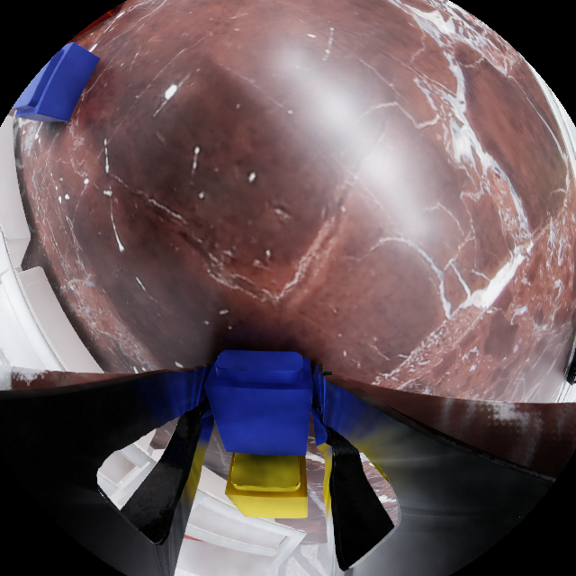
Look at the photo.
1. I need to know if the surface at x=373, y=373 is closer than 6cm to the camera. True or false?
false
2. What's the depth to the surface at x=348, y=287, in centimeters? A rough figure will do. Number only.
7
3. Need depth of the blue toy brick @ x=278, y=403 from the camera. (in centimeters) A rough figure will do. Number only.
6
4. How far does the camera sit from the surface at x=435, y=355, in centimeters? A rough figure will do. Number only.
8
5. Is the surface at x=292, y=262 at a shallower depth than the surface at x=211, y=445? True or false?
true
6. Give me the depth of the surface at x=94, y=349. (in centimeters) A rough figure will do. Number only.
8
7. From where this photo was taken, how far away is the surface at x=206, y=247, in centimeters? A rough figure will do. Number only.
6
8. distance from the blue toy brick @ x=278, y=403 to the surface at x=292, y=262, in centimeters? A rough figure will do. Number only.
4
